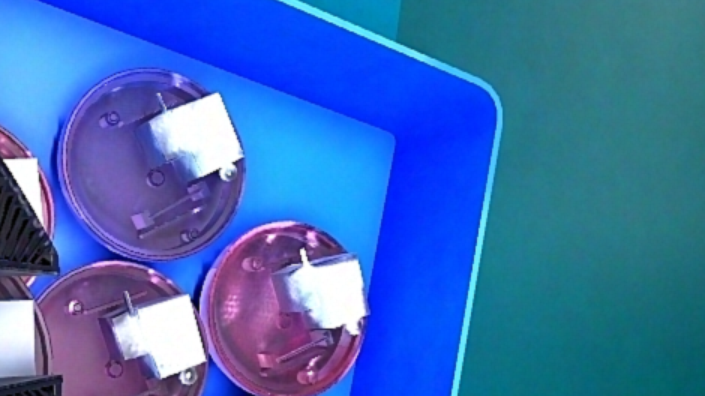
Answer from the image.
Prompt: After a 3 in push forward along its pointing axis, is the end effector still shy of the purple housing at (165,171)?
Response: yes

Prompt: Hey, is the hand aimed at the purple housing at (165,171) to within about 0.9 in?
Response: no

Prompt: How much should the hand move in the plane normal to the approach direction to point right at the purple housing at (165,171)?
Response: right: 0.1 in, up: 2.2 in

